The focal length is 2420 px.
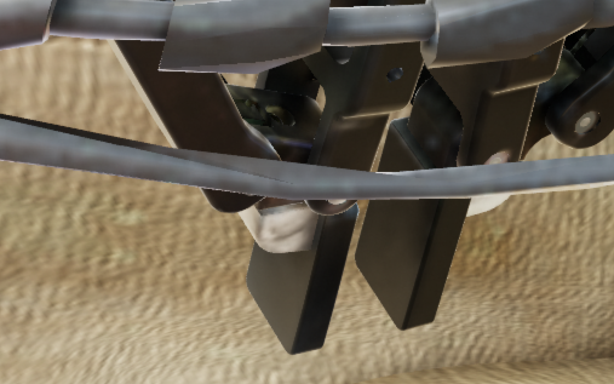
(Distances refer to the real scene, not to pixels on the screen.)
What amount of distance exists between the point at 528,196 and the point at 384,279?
0.068m

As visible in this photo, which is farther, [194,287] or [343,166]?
[194,287]

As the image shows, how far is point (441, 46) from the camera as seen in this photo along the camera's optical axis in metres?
0.212

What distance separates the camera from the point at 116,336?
1.745 feet

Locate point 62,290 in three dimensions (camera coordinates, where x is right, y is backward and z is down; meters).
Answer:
(-0.053, -0.525, 0.021)

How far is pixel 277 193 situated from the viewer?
0.228 metres

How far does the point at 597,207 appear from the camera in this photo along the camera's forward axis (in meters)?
0.536

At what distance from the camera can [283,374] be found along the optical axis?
0.531m

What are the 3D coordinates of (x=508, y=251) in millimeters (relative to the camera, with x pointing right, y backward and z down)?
(44, -534, 13)

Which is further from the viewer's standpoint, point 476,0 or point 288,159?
point 288,159

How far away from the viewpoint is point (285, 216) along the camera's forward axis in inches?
16.95

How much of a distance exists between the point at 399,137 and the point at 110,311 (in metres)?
0.105

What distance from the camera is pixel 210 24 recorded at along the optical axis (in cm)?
20.7

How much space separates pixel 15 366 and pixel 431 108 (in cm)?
12.9

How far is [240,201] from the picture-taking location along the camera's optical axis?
0.414 metres

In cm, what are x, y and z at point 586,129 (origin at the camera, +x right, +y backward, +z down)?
(5.1, -44.4, -1.2)

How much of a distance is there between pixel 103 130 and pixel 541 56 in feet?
0.346

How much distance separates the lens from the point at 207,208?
0.507 meters

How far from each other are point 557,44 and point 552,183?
0.613 feet

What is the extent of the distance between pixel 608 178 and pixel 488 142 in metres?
0.199

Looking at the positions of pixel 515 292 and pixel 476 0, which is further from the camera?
pixel 515 292

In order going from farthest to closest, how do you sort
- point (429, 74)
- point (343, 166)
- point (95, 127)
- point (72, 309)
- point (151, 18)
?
point (72, 309) → point (95, 127) → point (429, 74) → point (343, 166) → point (151, 18)

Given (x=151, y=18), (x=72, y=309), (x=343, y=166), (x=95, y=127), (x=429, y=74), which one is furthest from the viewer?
(x=72, y=309)
